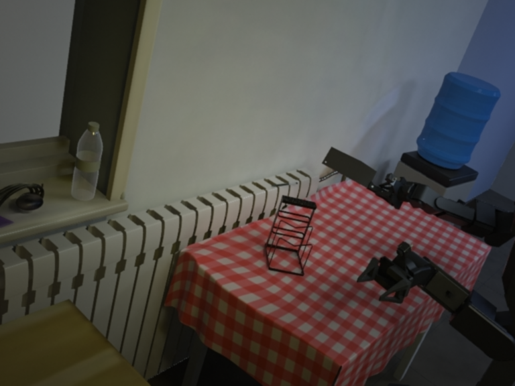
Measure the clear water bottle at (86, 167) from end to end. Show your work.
True size ≈ 22.2 cm
Edge pixels: (81, 200), (94, 122)
Apparent size = sqrt((94 - 81)^2 + (200 - 122)^2) = 79 px
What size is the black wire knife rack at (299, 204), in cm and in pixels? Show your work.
True size ≈ 24.6 cm
Edge pixels: (282, 272), (298, 198)
Apparent size = sqrt((298 - 282)^2 + (272 - 198)^2) = 76 px
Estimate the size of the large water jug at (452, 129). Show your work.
True size ≈ 44.3 cm
Edge pixels: (437, 164), (476, 77)
Apparent size = sqrt((476 - 437)^2 + (164 - 77)^2) = 95 px
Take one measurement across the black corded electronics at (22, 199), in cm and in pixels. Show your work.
True size ≈ 6.5 cm
Edge pixels: (22, 183), (22, 209)
Apparent size = 209 - 183 = 26 px
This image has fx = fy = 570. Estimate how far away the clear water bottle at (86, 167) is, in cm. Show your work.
Depth = focal length * true size / apparent size = 570 * 22.2 / 79 = 160.2 cm
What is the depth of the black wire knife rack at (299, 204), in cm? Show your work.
Depth = focal length * true size / apparent size = 570 * 24.6 / 76 = 184.5 cm
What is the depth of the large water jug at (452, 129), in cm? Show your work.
Depth = focal length * true size / apparent size = 570 * 44.3 / 95 = 265.8 cm
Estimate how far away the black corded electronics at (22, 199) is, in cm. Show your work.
Depth = focal length * true size / apparent size = 570 * 6.5 / 26 = 142.5 cm
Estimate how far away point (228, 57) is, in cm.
167.0
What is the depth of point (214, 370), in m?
2.405
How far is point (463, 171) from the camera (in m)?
2.792
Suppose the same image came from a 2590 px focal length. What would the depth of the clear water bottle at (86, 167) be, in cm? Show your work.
Depth = focal length * true size / apparent size = 2590 * 22.2 / 79 = 727.8 cm
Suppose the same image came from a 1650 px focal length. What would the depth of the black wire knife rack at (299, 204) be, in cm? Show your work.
Depth = focal length * true size / apparent size = 1650 * 24.6 / 76 = 534.1 cm
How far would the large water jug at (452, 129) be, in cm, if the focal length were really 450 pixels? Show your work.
Depth = focal length * true size / apparent size = 450 * 44.3 / 95 = 209.8 cm
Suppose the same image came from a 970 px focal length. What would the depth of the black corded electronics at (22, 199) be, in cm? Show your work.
Depth = focal length * true size / apparent size = 970 * 6.5 / 26 = 242.5 cm
